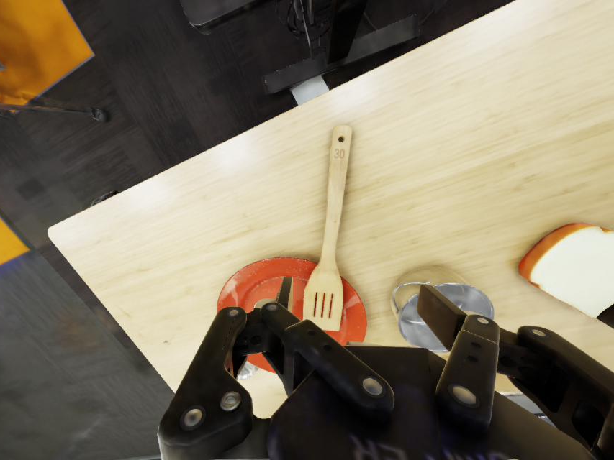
**I want to know how far the wooden spatula @ (x=322, y=284) is from the camera. (in mm)**
Around 324 mm.

**farther from camera: the spot at (x=57, y=66) or the spot at (x=139, y=241)?**
Farther: the spot at (x=57, y=66)

**The spot at (x=414, y=305) nearer to the lens than the spot at (x=214, y=358)?**
Nope.

**If I drew a straight line from the wooden spatula @ (x=322, y=284) to the spot at (x=414, y=305), how long would it be? (in mm)**
It comes to 167 mm.

**I need to know which of the spot at (x=434, y=131) and the spot at (x=351, y=28) is farther from the camera.**
It's the spot at (x=351, y=28).

**What's the range from the camera to the spot at (x=323, y=0)? (in mm)**
Approximately 836 mm.

